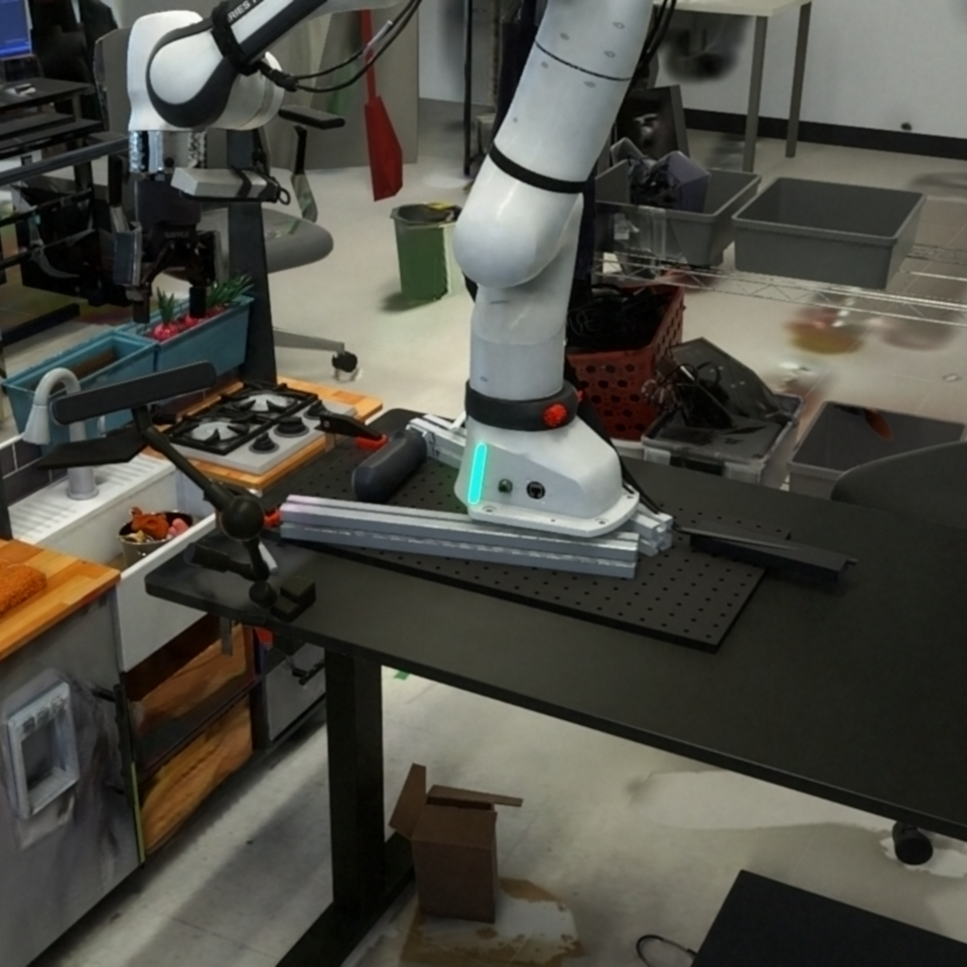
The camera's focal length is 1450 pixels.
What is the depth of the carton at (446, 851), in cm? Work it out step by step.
Physical span: about 19.7 cm
Endpoints: (431, 915), (461, 788)
Apparent span = sqrt((461 - 431)^2 + (915 - 788)^2) = 130 px
Distance = focal length * physical span / apparent span = 1450 * 19.7 / 130 = 219.7 cm
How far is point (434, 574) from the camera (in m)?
1.701
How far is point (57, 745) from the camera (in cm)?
201.7
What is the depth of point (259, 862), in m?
2.339
